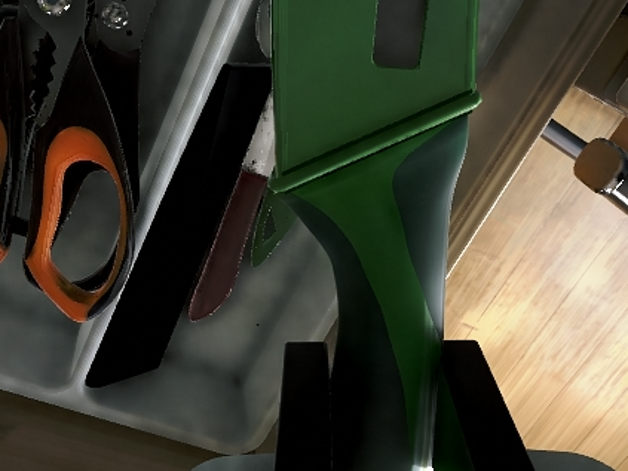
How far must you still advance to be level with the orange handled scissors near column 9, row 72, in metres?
0.16 m
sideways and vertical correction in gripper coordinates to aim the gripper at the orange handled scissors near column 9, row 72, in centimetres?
13 cm to the left / 4 cm up
